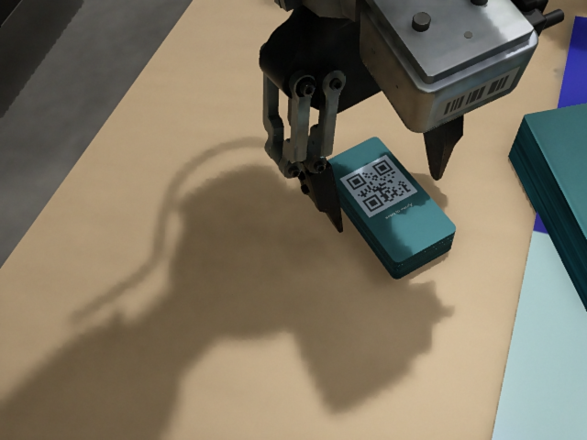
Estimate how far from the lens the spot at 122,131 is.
I'd estimate 386 millimeters.
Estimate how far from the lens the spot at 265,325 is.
I'd estimate 288 millimeters.
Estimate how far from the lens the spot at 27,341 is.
I'd estimate 304 millimeters.
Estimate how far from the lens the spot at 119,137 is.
I'd estimate 384 millimeters.
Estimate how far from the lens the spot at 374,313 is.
I'd estimate 283 millimeters.
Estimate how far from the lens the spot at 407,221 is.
I'd estimate 286 millimeters.
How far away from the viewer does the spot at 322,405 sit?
Close to 261 millimeters.
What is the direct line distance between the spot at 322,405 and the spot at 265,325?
That's roughly 54 millimeters.
